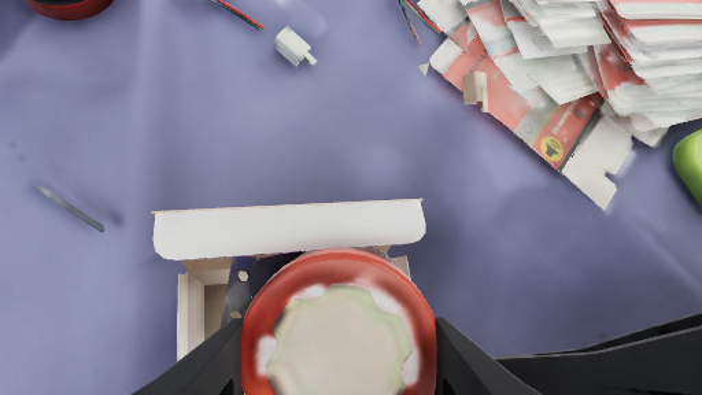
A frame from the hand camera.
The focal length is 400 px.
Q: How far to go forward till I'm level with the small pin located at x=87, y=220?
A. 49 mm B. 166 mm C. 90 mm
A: C
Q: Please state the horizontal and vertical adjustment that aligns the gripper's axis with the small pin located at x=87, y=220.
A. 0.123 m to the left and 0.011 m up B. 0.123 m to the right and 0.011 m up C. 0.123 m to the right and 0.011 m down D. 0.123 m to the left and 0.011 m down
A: D
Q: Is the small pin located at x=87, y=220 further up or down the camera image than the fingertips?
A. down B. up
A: B
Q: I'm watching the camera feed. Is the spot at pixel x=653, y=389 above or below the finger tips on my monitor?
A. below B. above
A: A
